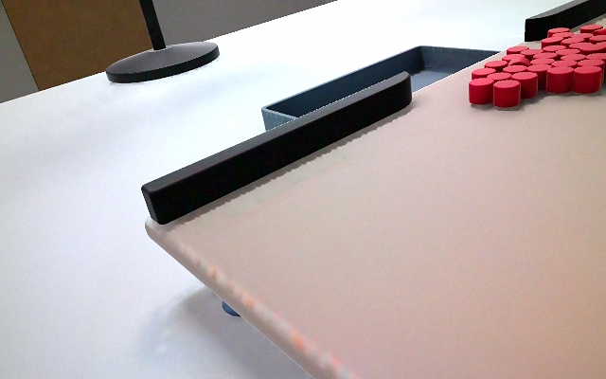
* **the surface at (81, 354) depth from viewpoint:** 96 mm
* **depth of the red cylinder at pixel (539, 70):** 124 mm
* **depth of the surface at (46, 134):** 234 mm
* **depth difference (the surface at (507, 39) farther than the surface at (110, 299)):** 132 mm
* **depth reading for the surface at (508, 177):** 92 mm
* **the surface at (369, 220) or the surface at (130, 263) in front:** the surface at (369, 220)
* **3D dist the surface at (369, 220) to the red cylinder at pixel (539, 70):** 69 mm
